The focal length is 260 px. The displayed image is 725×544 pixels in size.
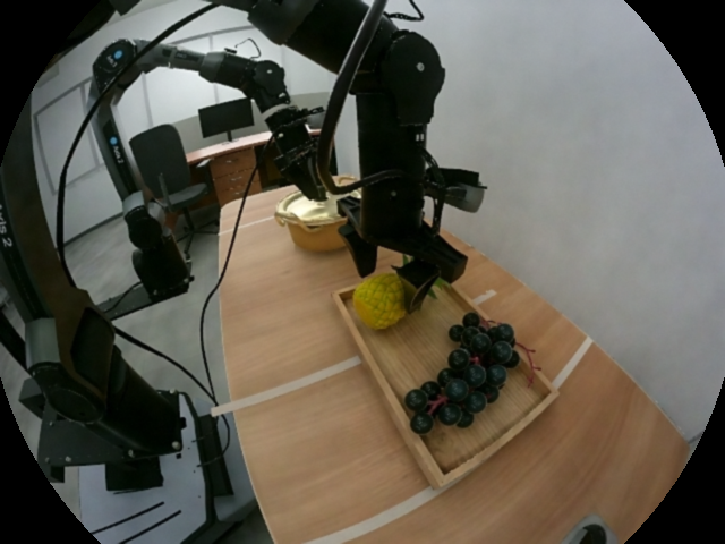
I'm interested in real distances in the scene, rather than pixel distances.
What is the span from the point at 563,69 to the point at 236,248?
2.040ft

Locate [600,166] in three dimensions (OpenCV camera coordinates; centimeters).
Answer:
(28.0, -12.4, 19.5)

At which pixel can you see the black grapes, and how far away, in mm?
(465, 384), 192 mm

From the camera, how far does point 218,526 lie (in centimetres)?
39.3

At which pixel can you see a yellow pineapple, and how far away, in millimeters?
[375,312], 269 millimeters

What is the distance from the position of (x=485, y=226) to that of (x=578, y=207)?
179 mm

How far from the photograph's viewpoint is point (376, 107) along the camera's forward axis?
0.513ft

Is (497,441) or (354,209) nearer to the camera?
(497,441)

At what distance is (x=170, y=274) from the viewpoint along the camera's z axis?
14.85 inches

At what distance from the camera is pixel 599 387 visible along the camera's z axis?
0.674 feet

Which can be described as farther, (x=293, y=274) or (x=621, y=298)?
(x=293, y=274)

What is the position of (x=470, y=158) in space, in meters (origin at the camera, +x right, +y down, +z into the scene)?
(0.183, -0.192, 0.385)

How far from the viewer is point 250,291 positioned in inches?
14.96

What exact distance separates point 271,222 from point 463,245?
1.386 feet

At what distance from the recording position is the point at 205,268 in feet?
5.69

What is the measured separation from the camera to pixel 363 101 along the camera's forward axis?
0.540ft

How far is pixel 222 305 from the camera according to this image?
1.169 feet

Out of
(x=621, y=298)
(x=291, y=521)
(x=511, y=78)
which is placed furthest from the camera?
(x=511, y=78)

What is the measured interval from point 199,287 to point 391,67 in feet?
6.04

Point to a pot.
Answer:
(304, 232)
